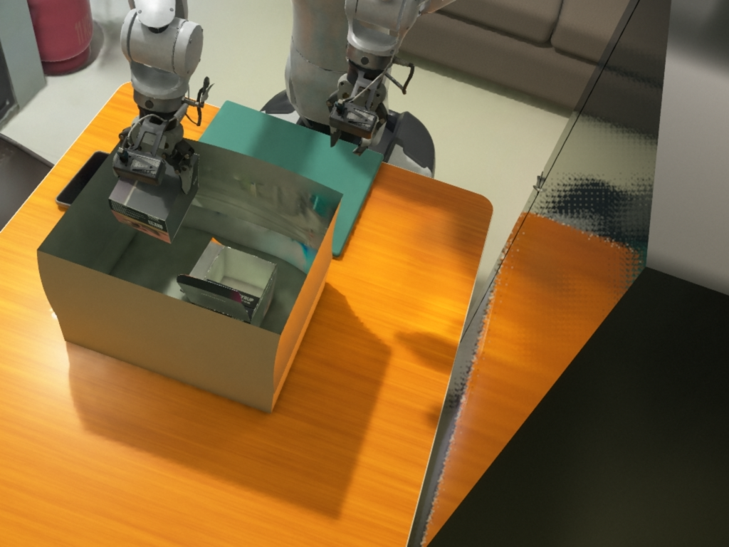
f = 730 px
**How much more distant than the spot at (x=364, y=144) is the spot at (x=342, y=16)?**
0.30 meters

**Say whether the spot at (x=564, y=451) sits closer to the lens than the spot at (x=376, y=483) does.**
yep

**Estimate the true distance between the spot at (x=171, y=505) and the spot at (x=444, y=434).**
0.48 meters

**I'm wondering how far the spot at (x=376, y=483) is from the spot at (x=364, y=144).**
0.57 meters

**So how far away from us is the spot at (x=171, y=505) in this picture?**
1.18 meters

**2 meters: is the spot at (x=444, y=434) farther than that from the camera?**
nope

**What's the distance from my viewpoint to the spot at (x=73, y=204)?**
1.17 meters

